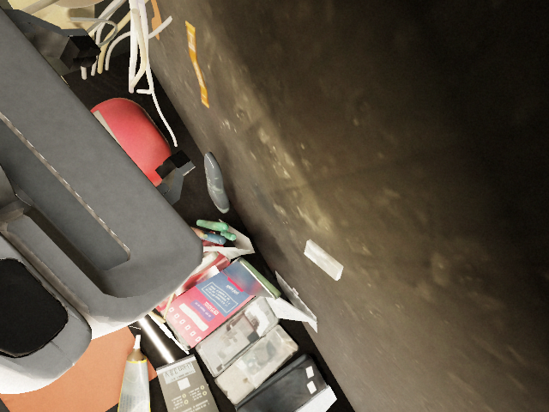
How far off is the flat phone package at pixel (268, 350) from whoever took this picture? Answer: The range from the camera to the flat phone package at pixel (268, 350) is 660 millimeters.
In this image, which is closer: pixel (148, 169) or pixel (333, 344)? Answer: Of pixel (148, 169) and pixel (333, 344), the shallower in depth is pixel (148, 169).
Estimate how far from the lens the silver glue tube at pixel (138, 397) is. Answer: The camera's distance to the silver glue tube at pixel (138, 397) comes out to 555 millimeters.
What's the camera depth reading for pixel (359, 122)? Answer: The z-distance from the camera to pixel (359, 122) is 212 millimeters.
